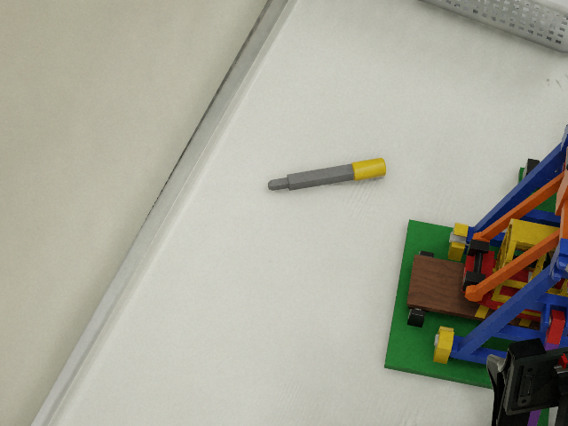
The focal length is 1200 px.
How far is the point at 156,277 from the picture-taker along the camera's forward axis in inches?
44.32

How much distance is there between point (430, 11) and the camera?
133.2 centimetres

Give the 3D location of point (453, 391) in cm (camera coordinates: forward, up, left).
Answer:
(107.3, -16.0, -15.2)

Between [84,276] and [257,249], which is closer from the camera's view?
[84,276]

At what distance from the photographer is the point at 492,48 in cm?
130.6

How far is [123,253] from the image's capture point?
1143mm

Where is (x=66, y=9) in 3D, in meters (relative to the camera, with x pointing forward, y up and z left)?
(0.821, 0.139, 0.149)

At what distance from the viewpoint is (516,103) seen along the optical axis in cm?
126.4

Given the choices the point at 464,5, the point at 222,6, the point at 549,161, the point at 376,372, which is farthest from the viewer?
the point at 464,5

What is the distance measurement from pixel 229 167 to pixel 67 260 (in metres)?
0.254

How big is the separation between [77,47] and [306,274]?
1.200 feet

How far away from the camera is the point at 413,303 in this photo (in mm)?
1088

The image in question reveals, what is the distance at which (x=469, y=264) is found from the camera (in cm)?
106.9

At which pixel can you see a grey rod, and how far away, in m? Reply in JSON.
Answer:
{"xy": [356, 171], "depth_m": 1.184}

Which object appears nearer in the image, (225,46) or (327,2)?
(225,46)

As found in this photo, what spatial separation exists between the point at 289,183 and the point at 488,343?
0.248 m

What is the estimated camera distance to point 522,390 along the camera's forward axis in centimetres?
75.4

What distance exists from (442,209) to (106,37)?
1.371 ft
